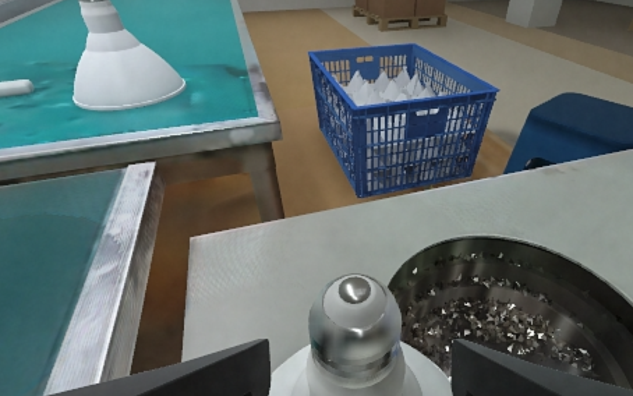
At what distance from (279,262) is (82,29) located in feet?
2.541

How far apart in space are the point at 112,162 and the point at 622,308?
1.527 ft

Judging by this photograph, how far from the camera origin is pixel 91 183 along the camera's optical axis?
271mm

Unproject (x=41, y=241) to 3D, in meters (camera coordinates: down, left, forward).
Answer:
(0.026, 0.150, 0.222)

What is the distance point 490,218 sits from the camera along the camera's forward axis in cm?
28.5

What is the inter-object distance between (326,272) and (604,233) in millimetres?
237

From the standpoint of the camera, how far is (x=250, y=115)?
0.395m

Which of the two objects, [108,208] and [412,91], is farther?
[412,91]

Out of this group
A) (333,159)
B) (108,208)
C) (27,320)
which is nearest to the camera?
(27,320)

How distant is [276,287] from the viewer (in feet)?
0.816

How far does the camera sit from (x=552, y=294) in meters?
0.275

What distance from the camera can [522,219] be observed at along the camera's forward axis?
28.0 centimetres

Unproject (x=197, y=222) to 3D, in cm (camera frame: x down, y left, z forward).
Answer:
(10.6, 45.3, 148.9)

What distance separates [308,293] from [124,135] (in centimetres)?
24.8

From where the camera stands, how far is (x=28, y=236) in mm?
228

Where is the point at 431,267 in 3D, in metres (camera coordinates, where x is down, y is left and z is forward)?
(0.063, -0.107, 0.296)

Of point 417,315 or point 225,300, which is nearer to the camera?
point 225,300

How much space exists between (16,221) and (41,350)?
113 millimetres

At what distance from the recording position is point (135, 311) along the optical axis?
7.52 inches

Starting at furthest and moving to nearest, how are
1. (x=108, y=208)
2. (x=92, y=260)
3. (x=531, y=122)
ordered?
(x=531, y=122) > (x=108, y=208) > (x=92, y=260)

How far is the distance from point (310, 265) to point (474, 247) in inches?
6.07

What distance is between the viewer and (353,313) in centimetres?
8.5
